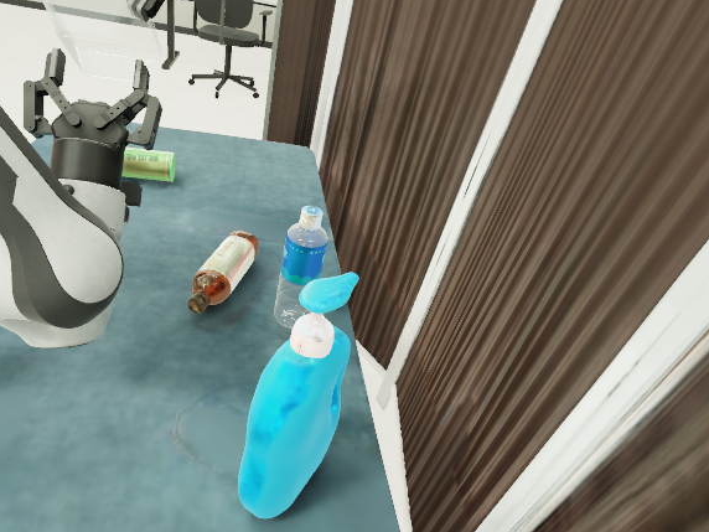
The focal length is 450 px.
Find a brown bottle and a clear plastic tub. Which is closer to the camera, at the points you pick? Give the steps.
Brown bottle: pixel (222, 263), depth ≈ 74.1 cm
Clear plastic tub: pixel (101, 16), depth ≈ 48.5 cm
Depths: 48.5 < 74.1
Answer: clear plastic tub
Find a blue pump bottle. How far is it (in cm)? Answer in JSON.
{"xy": [285, 432], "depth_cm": 37.8}
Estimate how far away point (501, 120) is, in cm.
96.0
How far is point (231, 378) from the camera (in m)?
0.631
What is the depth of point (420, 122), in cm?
114.5
